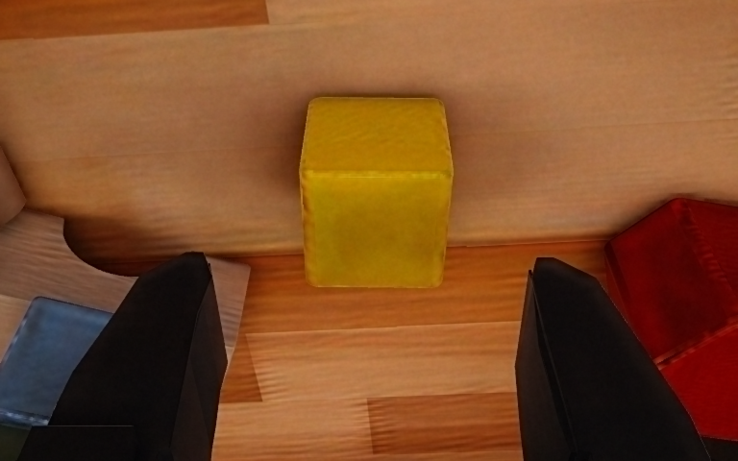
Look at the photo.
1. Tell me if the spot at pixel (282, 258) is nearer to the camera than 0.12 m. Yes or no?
no
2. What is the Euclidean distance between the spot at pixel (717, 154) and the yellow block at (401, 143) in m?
0.077
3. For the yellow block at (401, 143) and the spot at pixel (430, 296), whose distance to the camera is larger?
spot at pixel (430, 296)
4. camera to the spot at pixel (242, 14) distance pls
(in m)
0.147
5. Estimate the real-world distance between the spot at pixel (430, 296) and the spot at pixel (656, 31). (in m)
0.086
